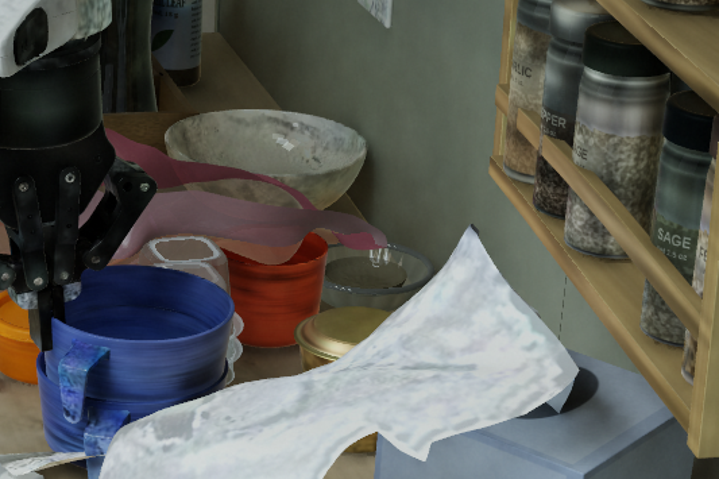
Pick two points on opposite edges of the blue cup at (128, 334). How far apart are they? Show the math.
Physical size: about 11.0 cm
Opposite edges: (44, 355), (234, 308)
Size in pixels = sqrt((234 - 44)^2 + (355 - 308)^2) = 196 px
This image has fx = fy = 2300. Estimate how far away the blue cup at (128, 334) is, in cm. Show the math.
Distance from the camera = focal length * physical size / size in pixels = 2300 * 11.0 / 196 = 129.1 cm
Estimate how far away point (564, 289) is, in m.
1.310
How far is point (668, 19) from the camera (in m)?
0.925
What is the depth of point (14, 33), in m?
1.103
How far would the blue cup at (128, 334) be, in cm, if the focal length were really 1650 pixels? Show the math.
Distance from the camera = focal length * physical size / size in pixels = 1650 * 11.0 / 196 = 92.6 cm
